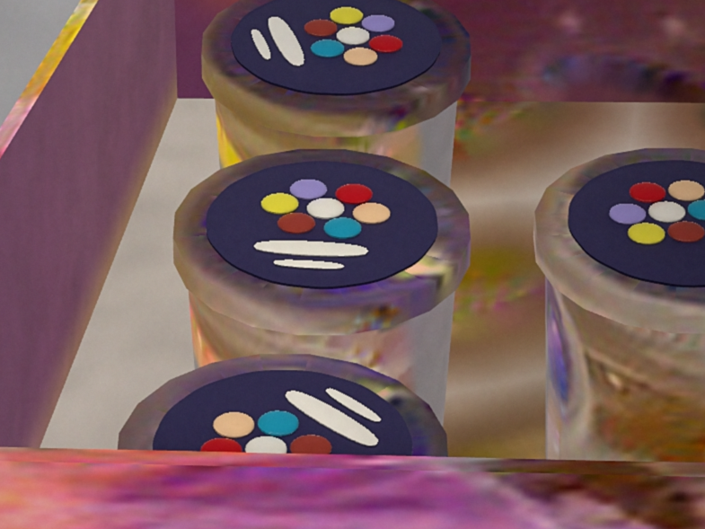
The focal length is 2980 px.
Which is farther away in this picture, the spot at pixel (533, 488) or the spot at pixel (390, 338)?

spot at pixel (390, 338)

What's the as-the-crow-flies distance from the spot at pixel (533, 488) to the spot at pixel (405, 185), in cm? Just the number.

10.6

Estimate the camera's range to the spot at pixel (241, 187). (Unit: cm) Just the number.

48.5

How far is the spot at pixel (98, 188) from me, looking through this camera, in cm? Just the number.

53.8

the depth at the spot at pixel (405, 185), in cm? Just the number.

48.6

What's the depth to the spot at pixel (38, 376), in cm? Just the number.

50.3

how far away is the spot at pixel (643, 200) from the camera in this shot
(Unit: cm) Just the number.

48.2

